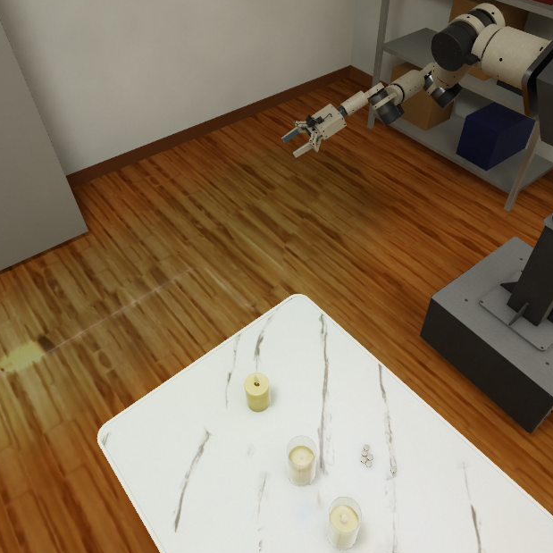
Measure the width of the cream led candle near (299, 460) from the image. 4.9 cm
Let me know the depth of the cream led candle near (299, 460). 85.9 cm
